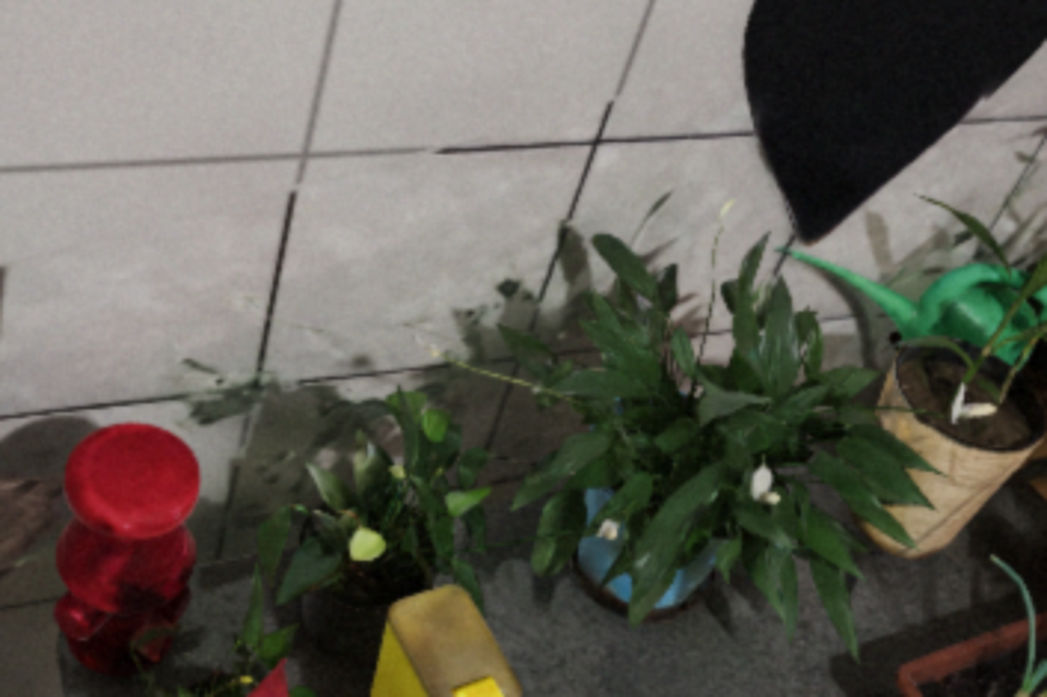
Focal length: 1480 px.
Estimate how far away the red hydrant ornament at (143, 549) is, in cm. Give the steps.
Physical span ≈ 12.2 cm
Opposite edges: (56, 544), (195, 553)
Span in pixels = √((195 - 56)² + (553 - 544)²) = 139 px
Depth = focal length × physical span / span in pixels = 1480 × 12.2 / 139 = 129.9 cm
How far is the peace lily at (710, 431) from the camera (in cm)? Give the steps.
Physical span ≈ 37.0 cm
Opposite edges: (537, 404), (933, 466)
Span in pixels = √((933 - 537)² + (466 - 404)²) = 401 px
Depth = focal length × physical span / span in pixels = 1480 × 37.0 / 401 = 136.6 cm
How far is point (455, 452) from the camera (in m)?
1.43
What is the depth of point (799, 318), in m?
1.49
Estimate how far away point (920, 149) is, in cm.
169.7
